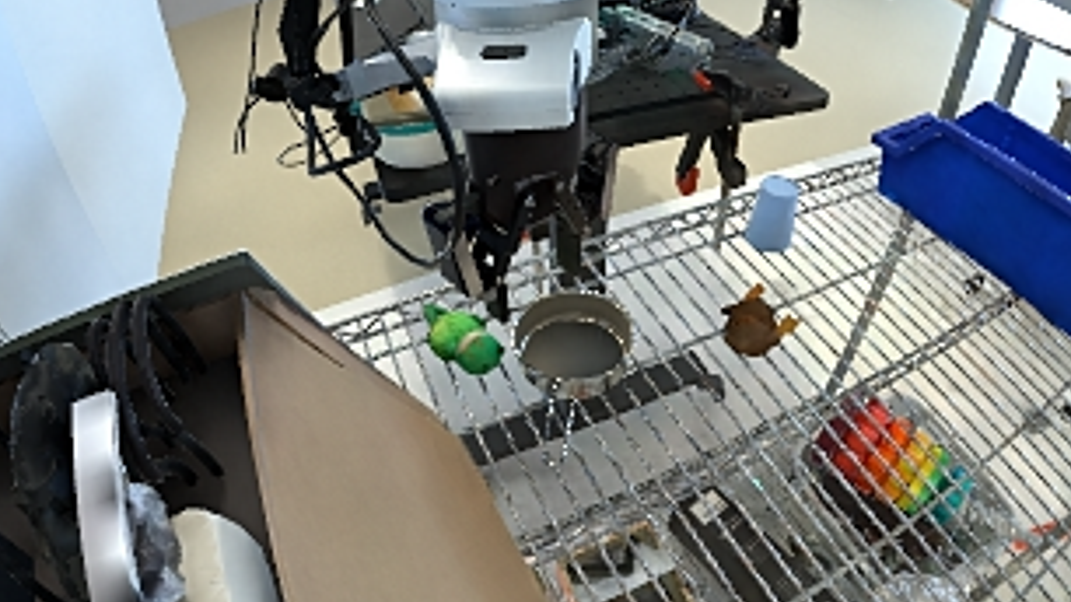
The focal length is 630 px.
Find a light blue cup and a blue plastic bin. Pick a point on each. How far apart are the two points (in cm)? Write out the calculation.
Light blue cup: at (761, 236), depth ≈ 60.2 cm
Blue plastic bin: at (1058, 257), depth ≈ 51.8 cm
Difference across the image ≈ 30.0 cm
Depth difference = 60.2 - 51.8 = 8.4 cm
Distance = √(difference across the image² + depth difference²) = √(30.0² + 8.4²) = 31.2 cm
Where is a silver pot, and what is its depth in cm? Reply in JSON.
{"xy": [561, 358], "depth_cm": 50.3}
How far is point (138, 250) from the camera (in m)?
1.430
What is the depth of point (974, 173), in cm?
56.7
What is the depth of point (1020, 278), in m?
0.570
